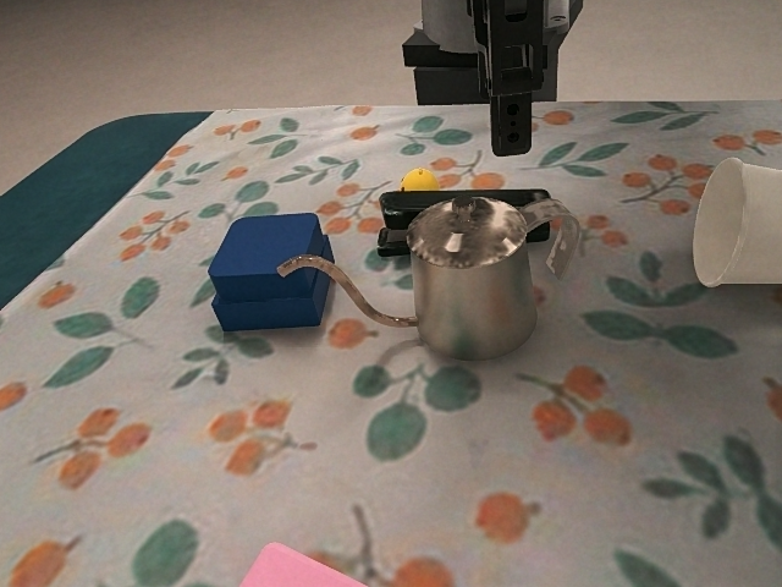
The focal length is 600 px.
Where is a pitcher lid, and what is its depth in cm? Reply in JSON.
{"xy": [450, 232], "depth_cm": 31.5}
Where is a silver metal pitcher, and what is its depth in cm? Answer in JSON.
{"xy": [474, 314], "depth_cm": 32.3}
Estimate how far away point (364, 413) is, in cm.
33.0
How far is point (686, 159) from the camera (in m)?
0.473
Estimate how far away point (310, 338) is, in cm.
38.2
